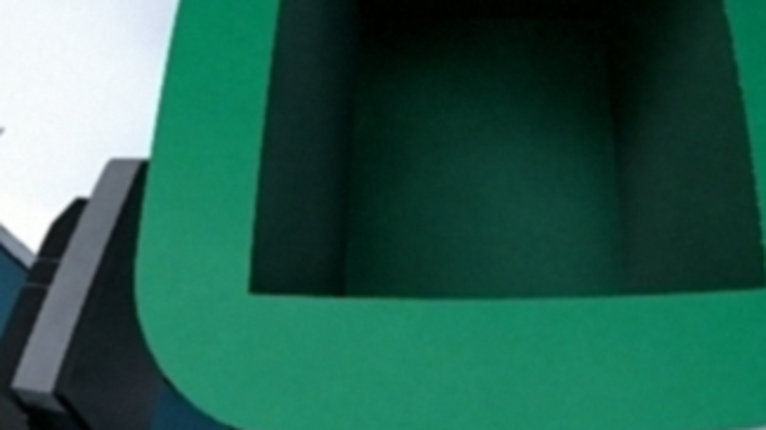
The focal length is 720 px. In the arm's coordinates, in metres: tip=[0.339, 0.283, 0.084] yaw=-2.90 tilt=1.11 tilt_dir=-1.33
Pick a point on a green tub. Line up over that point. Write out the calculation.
Green tub: pixel (410, 178)
Spot straight below the gripper: (480, 212)
Error right in the image ~ -0.011 m
Error up in the image ~ 0.006 m
Image right, in the arm's axes = (cos(yaw), sin(yaw)) = (cos(-2.90), sin(-2.90)) = (-0.971, -0.239)
Image up, in the arm's axes = (-sin(yaw), cos(yaw)) = (0.239, -0.971)
Move = error right * image right + error up * image up = -0.011 * (-0.971, -0.239) + 0.006 * (0.239, -0.971) = (0.012, -0.003) m
Target = tip + move = (0.339, 0.283) + (0.012, -0.003) = (0.351, 0.280) m
Distance to move = sqrt(0.012**2 + (-0.003)**2) = 0.012 m
Lined up before the move (within 0.02 m)? 0.012 < 0.02, so yes
